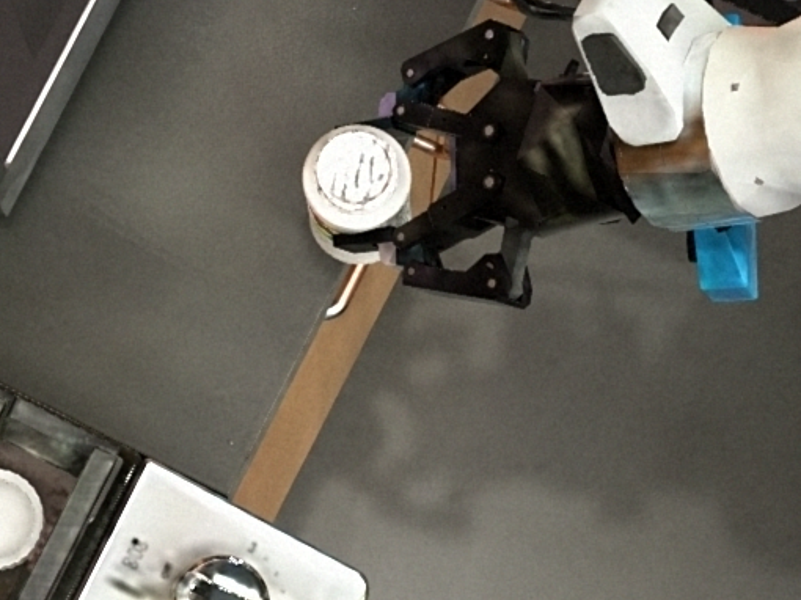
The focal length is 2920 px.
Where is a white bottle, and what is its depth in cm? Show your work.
Pixel: (349, 168)
Opposite edges: (304, 193), (409, 193)
Size in the image = 409 − 304 = 105 px
True size ≈ 5.1 cm
Depth = focal length × true size / size in the image = 2920 × 5.1 / 105 = 141.8 cm
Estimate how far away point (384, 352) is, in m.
2.408
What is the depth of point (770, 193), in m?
1.291
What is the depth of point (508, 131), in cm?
139.4
